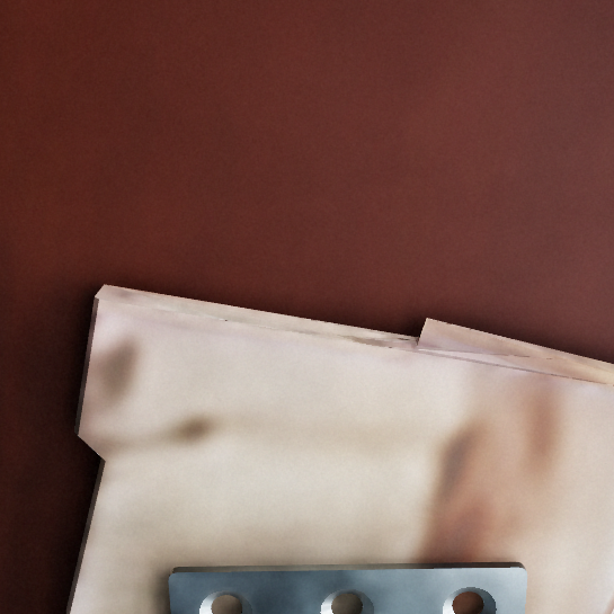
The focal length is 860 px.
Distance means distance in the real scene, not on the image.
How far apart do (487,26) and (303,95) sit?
2.2 centimetres

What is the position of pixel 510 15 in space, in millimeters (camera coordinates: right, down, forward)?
(23, -33, 98)

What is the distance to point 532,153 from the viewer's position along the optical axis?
0.103m

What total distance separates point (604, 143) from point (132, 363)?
0.202 ft

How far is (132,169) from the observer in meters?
0.103

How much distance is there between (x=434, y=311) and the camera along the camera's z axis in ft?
0.356

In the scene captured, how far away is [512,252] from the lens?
10.6 cm

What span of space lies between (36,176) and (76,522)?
0.047 metres

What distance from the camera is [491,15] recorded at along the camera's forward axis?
0.098 meters

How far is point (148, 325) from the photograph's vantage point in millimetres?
102

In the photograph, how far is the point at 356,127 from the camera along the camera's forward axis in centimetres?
10.2

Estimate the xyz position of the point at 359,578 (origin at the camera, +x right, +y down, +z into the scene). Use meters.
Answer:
(0.007, 0.035, 0.110)

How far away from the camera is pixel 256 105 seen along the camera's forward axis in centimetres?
10.1

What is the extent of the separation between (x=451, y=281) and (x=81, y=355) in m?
0.048

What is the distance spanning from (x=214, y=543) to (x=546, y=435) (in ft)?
0.145

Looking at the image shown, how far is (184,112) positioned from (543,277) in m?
0.048

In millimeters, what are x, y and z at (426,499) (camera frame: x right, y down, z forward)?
(15, 24, 109)

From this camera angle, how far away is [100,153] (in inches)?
4.03
